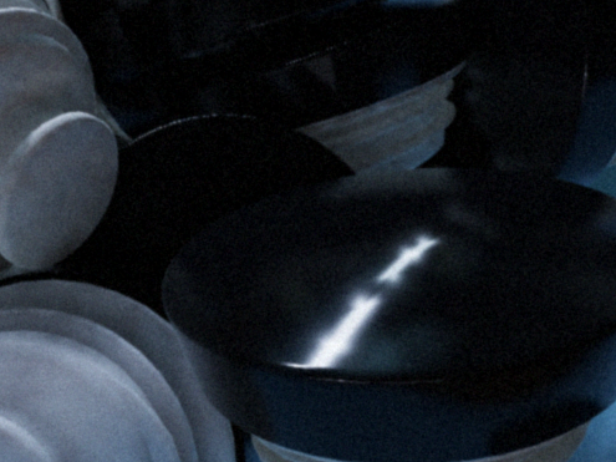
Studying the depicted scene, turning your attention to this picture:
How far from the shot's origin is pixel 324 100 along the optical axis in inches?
6.60

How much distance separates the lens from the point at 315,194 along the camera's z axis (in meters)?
0.139

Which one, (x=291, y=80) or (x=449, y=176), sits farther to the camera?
(x=291, y=80)

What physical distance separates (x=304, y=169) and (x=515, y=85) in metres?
0.057

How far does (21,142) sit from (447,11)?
0.334ft

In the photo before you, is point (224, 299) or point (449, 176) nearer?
point (224, 299)

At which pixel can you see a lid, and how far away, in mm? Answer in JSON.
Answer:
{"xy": [388, 395], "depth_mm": 87}

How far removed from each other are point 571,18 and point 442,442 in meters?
0.107

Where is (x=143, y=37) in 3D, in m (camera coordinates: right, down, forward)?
(-0.043, -0.050, 0.190)

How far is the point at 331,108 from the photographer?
0.169 metres

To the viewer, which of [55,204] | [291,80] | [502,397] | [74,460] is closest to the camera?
[502,397]

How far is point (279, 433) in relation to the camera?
0.098m

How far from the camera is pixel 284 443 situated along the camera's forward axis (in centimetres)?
9.8

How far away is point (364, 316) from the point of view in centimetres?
9.5

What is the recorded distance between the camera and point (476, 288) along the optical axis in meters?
0.097

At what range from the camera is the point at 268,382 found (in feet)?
0.303

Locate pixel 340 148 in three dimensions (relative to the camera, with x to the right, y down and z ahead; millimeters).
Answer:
(8, -20, 179)

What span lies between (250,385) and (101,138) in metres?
0.065
